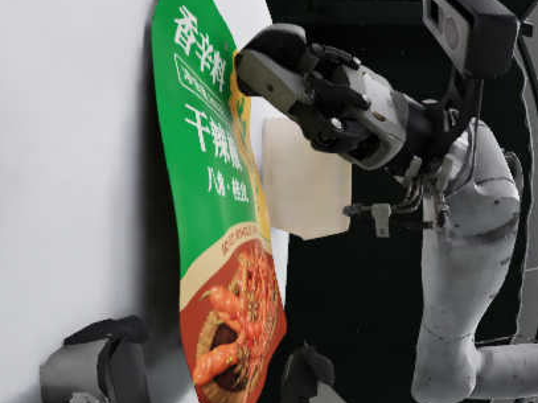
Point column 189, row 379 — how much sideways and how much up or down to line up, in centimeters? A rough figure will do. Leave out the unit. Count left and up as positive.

[2, -5]

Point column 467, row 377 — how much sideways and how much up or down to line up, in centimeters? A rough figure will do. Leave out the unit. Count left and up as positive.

[-32, -20]

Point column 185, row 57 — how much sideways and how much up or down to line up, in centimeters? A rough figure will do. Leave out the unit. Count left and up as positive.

[2, 13]

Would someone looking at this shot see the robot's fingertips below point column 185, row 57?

yes

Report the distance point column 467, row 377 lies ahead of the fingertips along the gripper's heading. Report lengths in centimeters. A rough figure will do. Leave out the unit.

11

